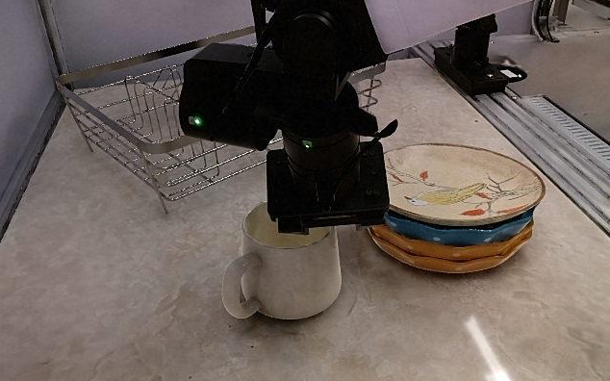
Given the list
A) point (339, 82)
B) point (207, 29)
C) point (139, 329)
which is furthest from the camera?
point (207, 29)

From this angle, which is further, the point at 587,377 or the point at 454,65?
the point at 454,65

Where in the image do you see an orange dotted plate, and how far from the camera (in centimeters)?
(496, 261), 59.8 centimeters

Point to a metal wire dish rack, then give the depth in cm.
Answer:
(164, 147), 64.6 cm

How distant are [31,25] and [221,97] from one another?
821mm

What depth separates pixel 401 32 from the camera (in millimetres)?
337

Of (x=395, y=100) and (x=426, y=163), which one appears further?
(x=395, y=100)

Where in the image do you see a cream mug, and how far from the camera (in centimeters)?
[298,279], 53.4 centimeters

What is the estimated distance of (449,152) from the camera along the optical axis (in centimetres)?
72.5

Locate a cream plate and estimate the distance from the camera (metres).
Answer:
(425, 167), 0.707 metres

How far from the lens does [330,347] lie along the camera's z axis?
20.84 inches

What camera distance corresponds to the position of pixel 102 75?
1.196 meters

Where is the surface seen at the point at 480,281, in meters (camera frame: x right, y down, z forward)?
(0.184, 0.095, 0.601)

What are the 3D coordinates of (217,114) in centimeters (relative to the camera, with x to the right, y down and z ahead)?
(-6.1, -5.3, 40.5)

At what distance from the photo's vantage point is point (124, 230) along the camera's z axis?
0.700m

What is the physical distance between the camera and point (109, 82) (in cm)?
120.6

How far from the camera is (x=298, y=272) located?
531mm

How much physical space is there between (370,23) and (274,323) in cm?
32.4

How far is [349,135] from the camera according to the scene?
1.304ft

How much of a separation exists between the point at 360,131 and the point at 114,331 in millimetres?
332

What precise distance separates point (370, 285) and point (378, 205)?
15.7cm
